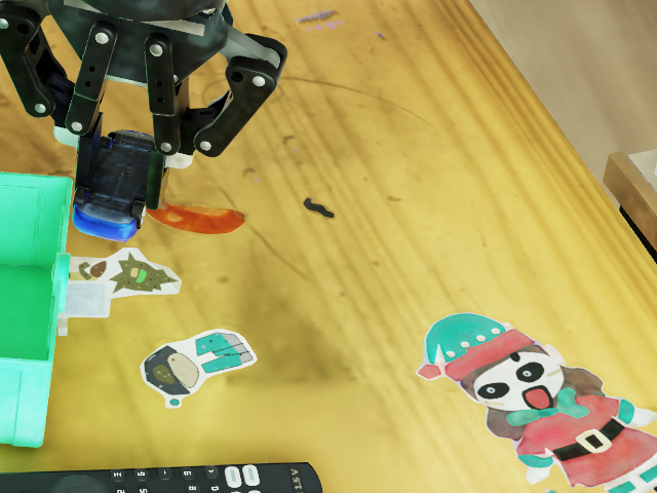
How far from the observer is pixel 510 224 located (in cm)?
139.9

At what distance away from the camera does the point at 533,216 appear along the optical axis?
140.7cm

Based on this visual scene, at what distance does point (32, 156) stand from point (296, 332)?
0.634ft

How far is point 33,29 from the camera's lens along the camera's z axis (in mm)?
1145

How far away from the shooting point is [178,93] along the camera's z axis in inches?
45.69

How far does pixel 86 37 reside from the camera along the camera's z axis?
1.15m

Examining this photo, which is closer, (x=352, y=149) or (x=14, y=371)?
(x=14, y=371)

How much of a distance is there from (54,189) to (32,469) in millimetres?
155

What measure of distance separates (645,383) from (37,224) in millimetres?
323

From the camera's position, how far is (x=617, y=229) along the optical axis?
1.41 metres

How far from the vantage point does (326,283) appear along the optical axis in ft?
4.41

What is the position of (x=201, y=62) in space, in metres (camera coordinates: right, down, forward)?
(-0.057, -0.083, 1.143)

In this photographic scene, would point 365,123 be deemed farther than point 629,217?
No

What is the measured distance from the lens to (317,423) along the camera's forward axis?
126.5 cm

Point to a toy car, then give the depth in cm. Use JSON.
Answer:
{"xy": [122, 166], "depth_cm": 121.0}

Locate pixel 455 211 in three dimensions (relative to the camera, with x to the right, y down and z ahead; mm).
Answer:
(70, -19, 1403)

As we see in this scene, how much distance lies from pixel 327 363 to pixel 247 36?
0.22 meters

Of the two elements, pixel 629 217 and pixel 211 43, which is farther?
pixel 629 217
